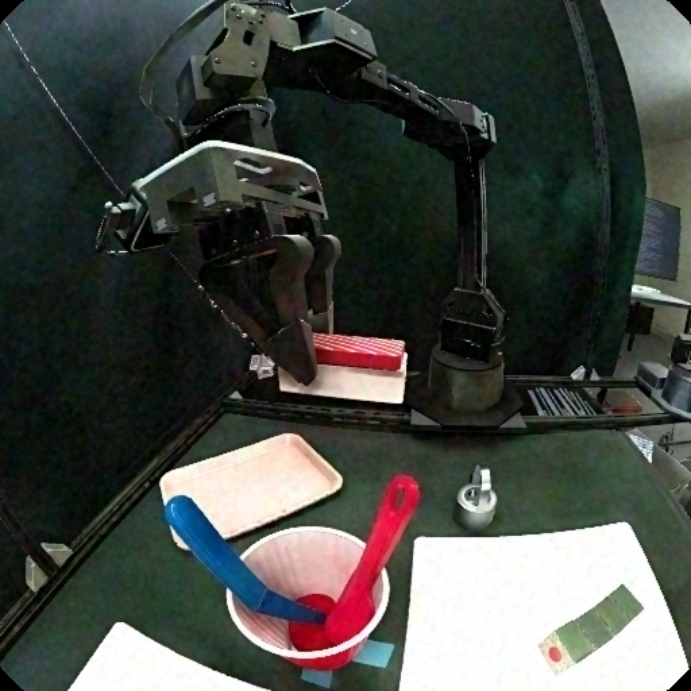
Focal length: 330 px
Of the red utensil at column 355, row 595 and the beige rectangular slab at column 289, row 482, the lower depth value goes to the red utensil.
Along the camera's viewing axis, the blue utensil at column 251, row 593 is 15.3 centimetres out.
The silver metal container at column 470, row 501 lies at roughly 34.3 centimetres from the camera.
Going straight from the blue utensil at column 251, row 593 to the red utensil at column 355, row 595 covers 6.7 centimetres.
